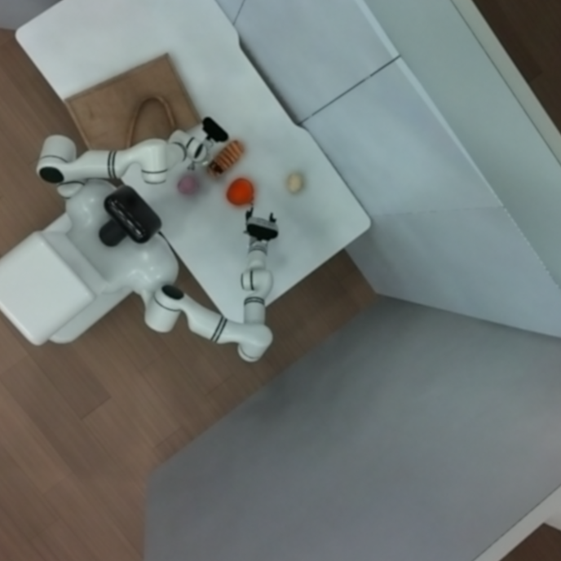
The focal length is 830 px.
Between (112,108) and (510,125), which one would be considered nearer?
(510,125)

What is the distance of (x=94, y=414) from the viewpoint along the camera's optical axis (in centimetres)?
348.3

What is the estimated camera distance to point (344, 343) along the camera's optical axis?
10.962ft

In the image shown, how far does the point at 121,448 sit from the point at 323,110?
1770mm

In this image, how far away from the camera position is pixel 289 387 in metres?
3.298

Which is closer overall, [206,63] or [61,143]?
[61,143]

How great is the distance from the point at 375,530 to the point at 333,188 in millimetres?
1336

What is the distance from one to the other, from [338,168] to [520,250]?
104.0 centimetres

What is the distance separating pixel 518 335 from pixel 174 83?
1357 millimetres

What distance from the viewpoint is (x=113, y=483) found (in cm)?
351.2

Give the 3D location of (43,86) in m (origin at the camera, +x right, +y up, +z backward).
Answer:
(-0.962, 0.791, -3.369)

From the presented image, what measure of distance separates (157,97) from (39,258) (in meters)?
1.087

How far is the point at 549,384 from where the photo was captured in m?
1.857

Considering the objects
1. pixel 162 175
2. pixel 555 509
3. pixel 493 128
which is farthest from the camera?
pixel 162 175

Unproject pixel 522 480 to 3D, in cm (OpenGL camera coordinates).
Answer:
(46.4, -38.4, -158.8)

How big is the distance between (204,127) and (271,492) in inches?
42.52

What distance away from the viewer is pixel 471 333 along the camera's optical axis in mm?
2478

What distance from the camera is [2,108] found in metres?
3.350

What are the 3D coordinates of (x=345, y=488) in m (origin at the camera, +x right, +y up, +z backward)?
(0.163, -0.521, -2.096)

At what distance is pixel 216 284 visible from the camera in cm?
278.7

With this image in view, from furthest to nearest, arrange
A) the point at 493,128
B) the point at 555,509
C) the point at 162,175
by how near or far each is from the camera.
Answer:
the point at 162,175 → the point at 493,128 → the point at 555,509

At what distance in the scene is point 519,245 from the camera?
1.880 m
